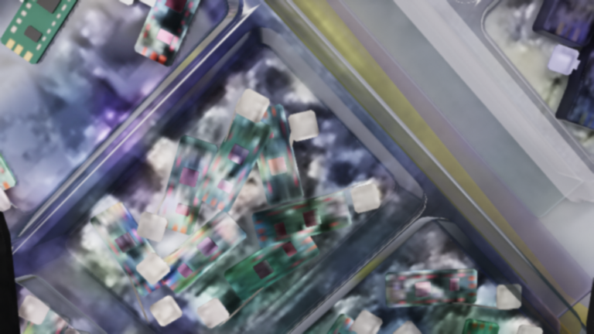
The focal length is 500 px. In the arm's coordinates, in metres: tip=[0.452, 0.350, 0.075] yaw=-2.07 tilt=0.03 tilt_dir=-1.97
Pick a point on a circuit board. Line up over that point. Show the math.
Circuit board: pixel (162, 18)
Where the gripper would land: (291, 174)
Error right in the image ~ -0.035 m
Error up in the image ~ 0.045 m
Image right, in the arm's axes = (cos(yaw), sin(yaw)) = (cos(-2.07), sin(-2.07)) = (-0.479, -0.878)
Image up, in the arm's axes = (-sin(yaw), cos(yaw)) = (0.878, -0.479)
Move = error right * image right + error up * image up = -0.035 * (-0.479, -0.878) + 0.045 * (0.878, -0.479) = (0.056, 0.009) m
Goal = tip + move = (0.452, 0.350) + (0.056, 0.009) = (0.508, 0.359) m
Length of the move = sqrt(0.056**2 + 0.009**2) = 0.057 m
Lined up to begin with (within 0.02 m)? 0.057 >= 0.02, so no
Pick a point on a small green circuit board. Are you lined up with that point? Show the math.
Small green circuit board: pixel (39, 14)
Where the gripper would land: (291, 174)
Error right in the image ~ -0.068 m
Error up in the image ~ 0.046 m
Image right, in the arm's axes = (cos(yaw), sin(yaw)) = (cos(-2.07), sin(-2.07)) = (-0.479, -0.878)
Image up, in the arm's axes = (-sin(yaw), cos(yaw)) = (0.878, -0.479)
Move = error right * image right + error up * image up = -0.068 * (-0.479, -0.878) + 0.046 * (0.878, -0.479) = (0.073, 0.038) m
Goal = tip + move = (0.452, 0.350) + (0.073, 0.038) = (0.525, 0.388) m
Length of the move = sqrt(0.073**2 + 0.038**2) = 0.082 m
Lined up (within 0.02 m)? 0.082 >= 0.02, so no
